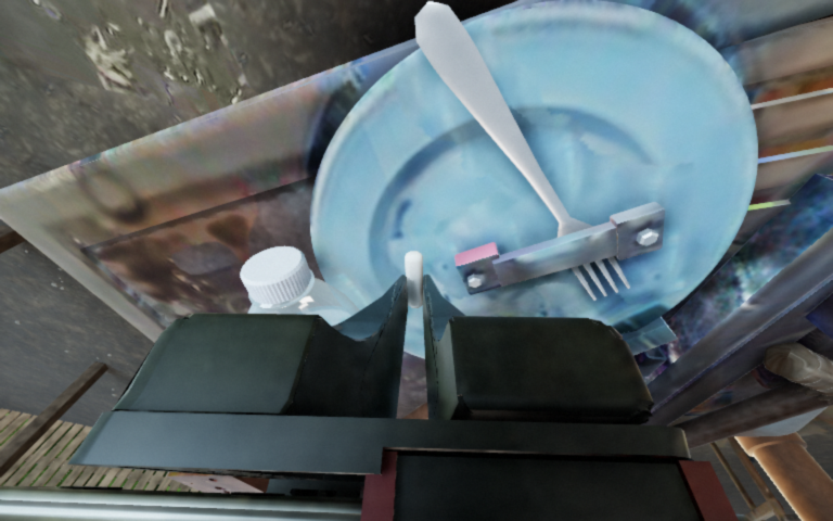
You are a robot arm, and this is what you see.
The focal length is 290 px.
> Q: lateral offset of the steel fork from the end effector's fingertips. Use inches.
right by 0.6 inches
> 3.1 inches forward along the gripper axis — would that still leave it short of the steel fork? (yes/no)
no
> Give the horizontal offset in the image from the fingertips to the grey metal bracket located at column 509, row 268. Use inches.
right by 2.0 inches
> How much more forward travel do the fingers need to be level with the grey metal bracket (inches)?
~0.5 inches
